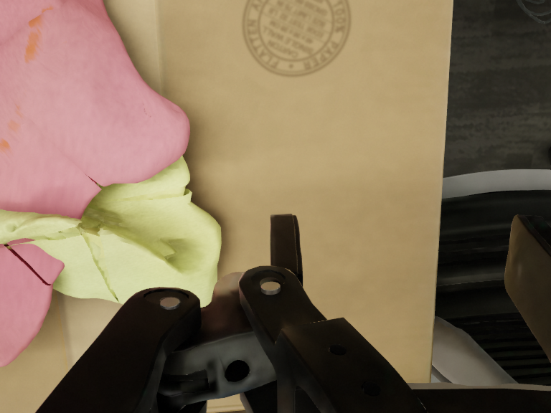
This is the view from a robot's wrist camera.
Let me know the depth of pixel [420, 361]. [cm] Roughly is fine. 39 centimeters
How far does the camera sit from pixel [18, 347] in cm? Roughly is fine. 33 centimeters
Estimate the camera's range to pixel [236, 79]. [cm] Roughly is fine. 32 centimeters
What's the z-distance of pixel [330, 310] from the camera in cm? Roughly is fine. 38 centimeters
What's the distance to pixel [513, 191] from the camera position in cm? Roughly is fine. 88 centimeters
What is the depth value of pixel [95, 32] in cm? Roughly is fine. 29 centimeters
Work out how far pixel [179, 74] is from the camera's viewpoint. [cm] Roughly is fine. 32 centimeters
